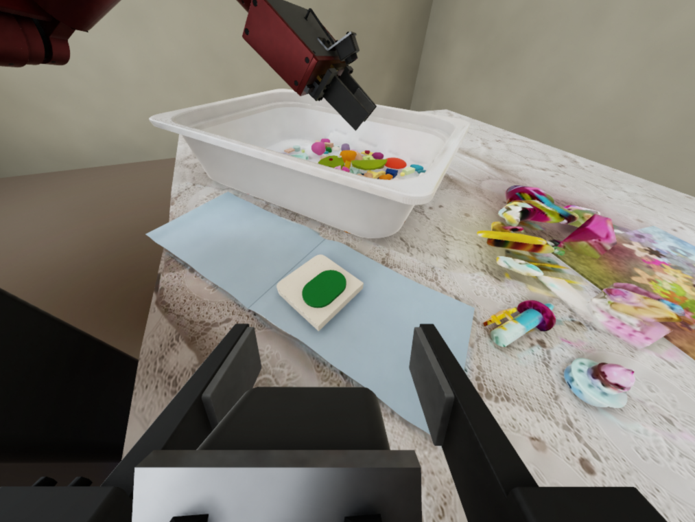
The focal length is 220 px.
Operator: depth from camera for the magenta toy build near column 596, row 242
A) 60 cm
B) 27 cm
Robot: B)
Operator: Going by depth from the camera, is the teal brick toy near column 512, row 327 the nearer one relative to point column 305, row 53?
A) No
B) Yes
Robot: B)
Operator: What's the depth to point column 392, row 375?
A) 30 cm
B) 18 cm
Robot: B)
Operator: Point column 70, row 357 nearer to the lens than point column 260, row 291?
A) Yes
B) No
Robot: B)
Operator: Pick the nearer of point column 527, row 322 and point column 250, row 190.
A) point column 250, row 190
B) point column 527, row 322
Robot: B)
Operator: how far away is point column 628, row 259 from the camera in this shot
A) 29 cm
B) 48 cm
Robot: A)
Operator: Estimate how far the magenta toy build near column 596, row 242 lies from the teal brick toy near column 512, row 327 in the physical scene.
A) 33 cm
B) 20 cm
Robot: B)
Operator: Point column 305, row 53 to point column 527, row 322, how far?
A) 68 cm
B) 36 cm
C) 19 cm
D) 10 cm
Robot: B)
